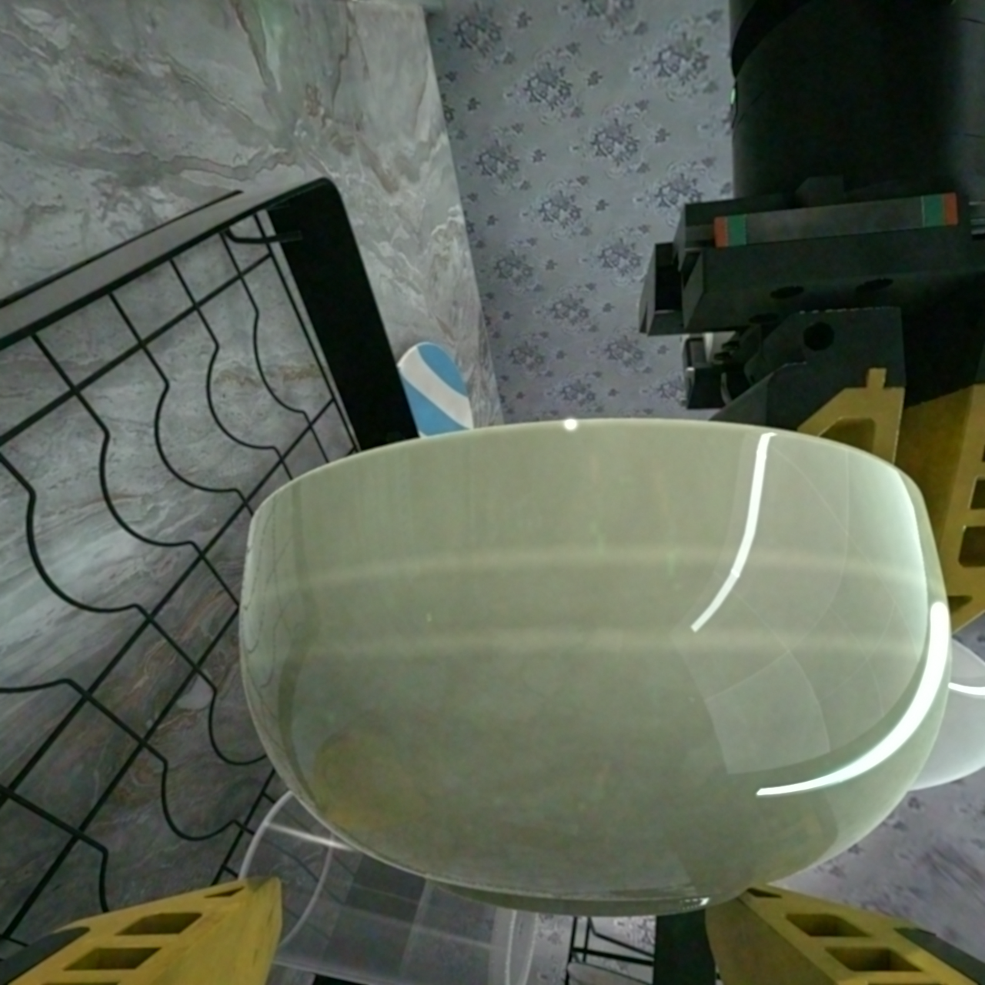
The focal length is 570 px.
- Say whether the black dish rack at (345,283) is left of the gripper. Reply YES or NO.
- YES
- to get to the surface at (229,34), which way does the gripper go and how far on each axis
[cm]
- 14.1 centimeters left; 32.3 centimeters up; 20.2 centimeters forward
- How far is it from the fingertips to the surface at (289,88)? [cm]
- approximately 42.7 centimeters
- Robot, how far forward along the approach axis is the black dish rack from your fingertips? [cm]
- approximately 19.5 centimeters
- Find the left/right offset of the surface at (70,752) relative to the tips of the gripper. [cm]
- 17.3 centimeters left
- in gripper frame, up/down to the black dish rack? [cm]
- 19.0 centimeters up
- Would the hand remain short of the surface at (70,752) following a 5 centimeters forward move along its axis? Reply YES or NO.
- YES
